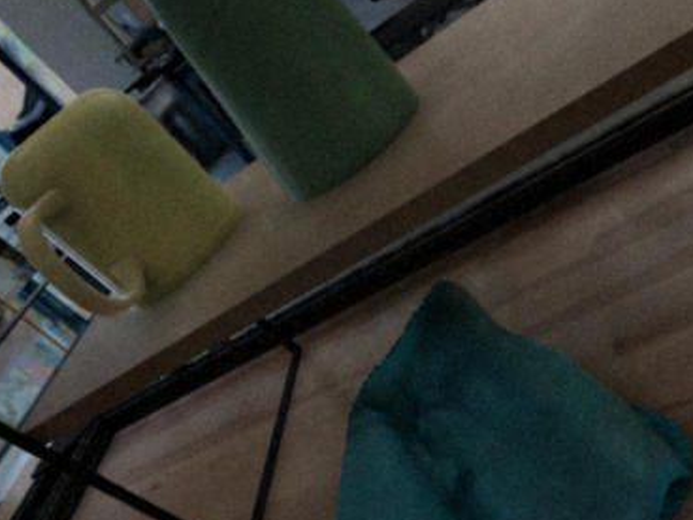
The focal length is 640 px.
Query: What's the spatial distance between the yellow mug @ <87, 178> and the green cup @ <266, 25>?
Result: 4.5 inches
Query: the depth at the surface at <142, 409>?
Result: 26.3 inches
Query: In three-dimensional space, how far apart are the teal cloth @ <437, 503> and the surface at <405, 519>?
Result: 0.9 inches
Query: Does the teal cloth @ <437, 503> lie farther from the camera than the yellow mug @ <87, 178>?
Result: no
